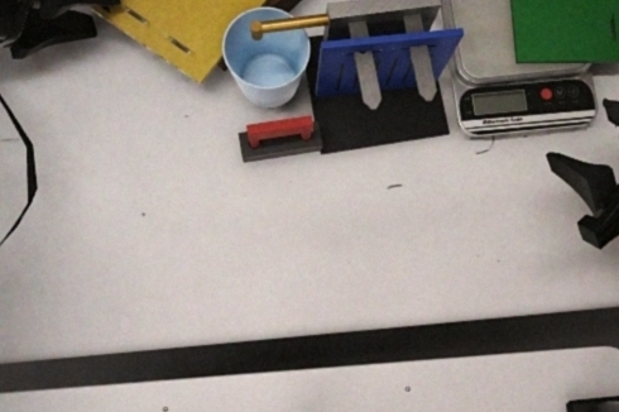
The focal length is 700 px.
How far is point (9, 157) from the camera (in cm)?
64.7
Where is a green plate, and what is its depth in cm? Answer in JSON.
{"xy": [558, 12], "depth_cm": 69.9}
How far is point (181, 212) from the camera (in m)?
0.657
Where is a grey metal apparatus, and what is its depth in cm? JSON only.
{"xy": [422, 109], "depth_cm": 70.1}
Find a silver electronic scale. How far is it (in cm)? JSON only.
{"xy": [512, 103], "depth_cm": 69.7}
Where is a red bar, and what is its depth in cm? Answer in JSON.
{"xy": [258, 134], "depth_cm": 62.0}
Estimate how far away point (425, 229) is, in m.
0.684
